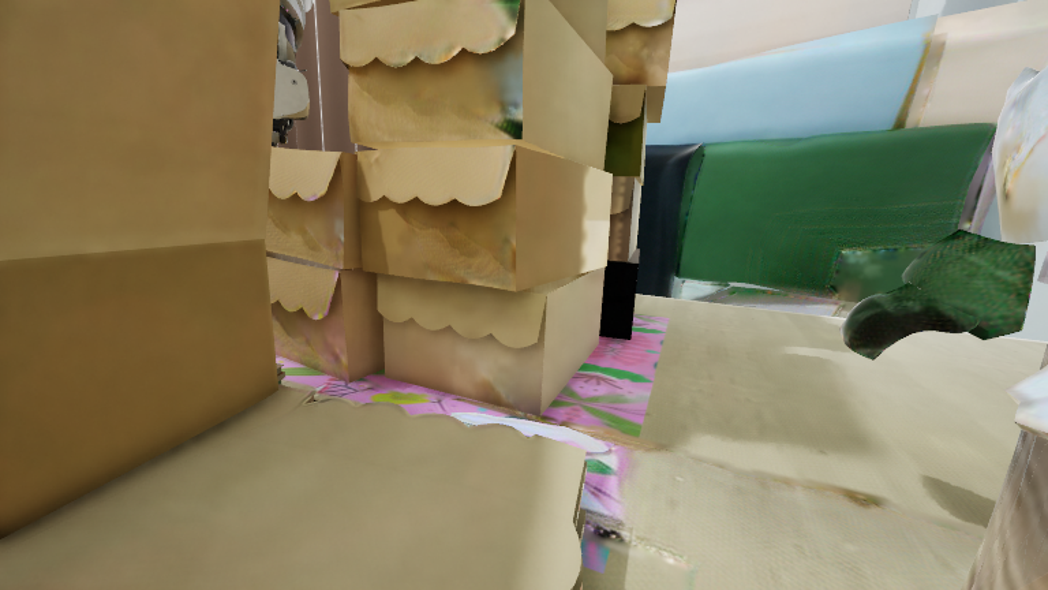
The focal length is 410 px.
In the real world, how wide is the cardboard box at (498, 243)?
=> around 6.7 cm
Actual length of the cardboard box at (498, 243), please.
=> around 16.8 cm
